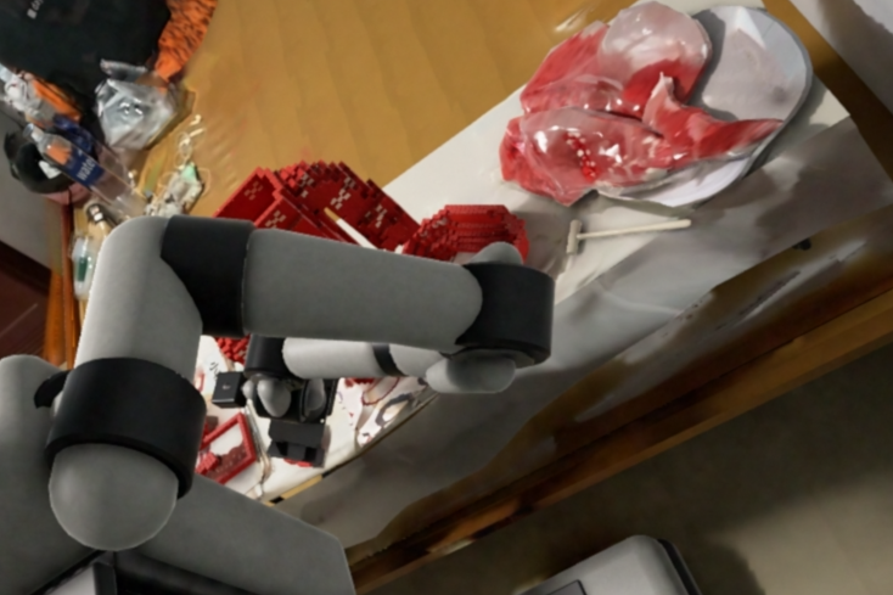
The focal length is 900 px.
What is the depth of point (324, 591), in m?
0.824
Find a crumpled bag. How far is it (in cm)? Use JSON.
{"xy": [129, 129], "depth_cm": 238.2}
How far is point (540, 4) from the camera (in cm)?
175.5
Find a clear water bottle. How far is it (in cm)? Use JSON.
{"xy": [101, 187], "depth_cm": 223.6}
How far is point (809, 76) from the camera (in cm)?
99.0
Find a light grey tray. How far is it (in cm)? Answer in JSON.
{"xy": [746, 37], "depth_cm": 105.1}
